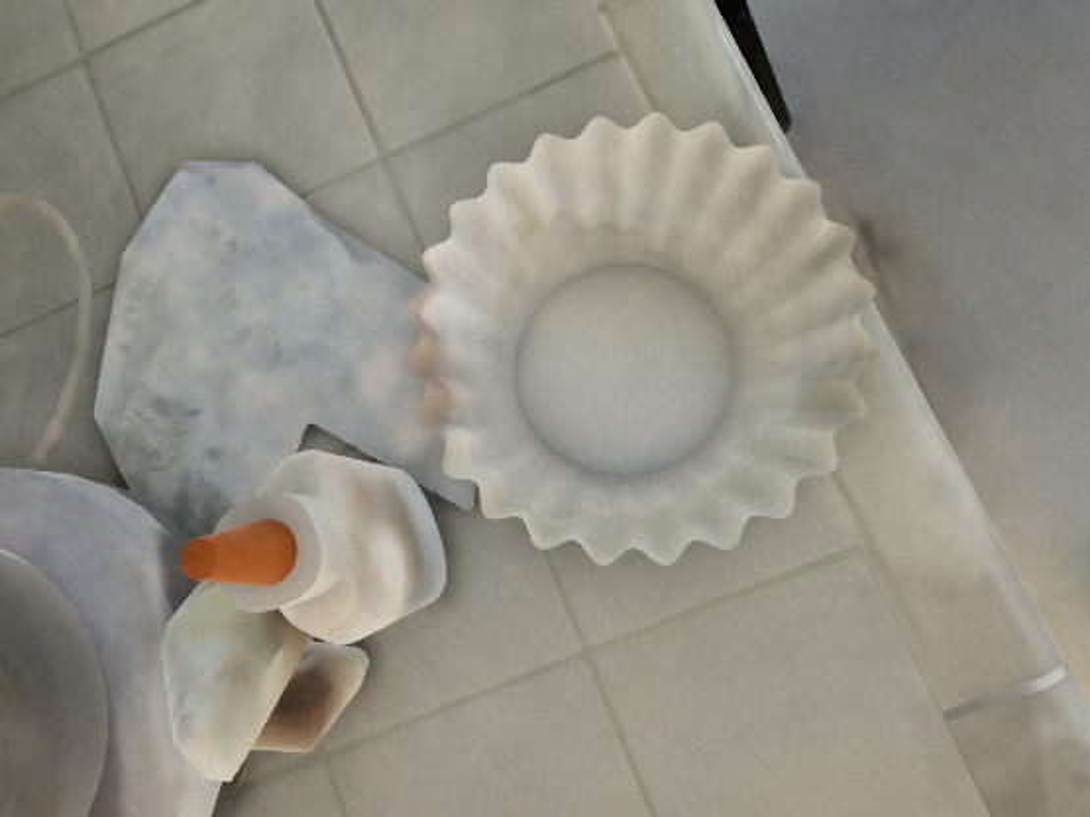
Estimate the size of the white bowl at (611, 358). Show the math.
Real size ≈ 14.2 cm
Edges: (420, 338), (873, 338)
Size in the image = 873 - 420 = 453 px
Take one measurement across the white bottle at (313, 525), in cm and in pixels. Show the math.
Real size ≈ 5.3 cm
Edges: (280, 462), (371, 634)
Size in the image = √((371 - 280)² + (634 - 462)²) = 195 px
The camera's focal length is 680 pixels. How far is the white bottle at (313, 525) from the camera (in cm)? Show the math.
Depth = focal length · real size / size in the image = 680 · 5.3 / 195 = 18.5 cm
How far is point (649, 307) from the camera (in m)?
0.272
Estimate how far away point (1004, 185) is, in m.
1.150
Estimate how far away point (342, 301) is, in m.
0.280
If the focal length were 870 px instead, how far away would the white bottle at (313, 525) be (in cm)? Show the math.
Depth = focal length · real size / size in the image = 870 · 5.3 / 195 = 23.6 cm
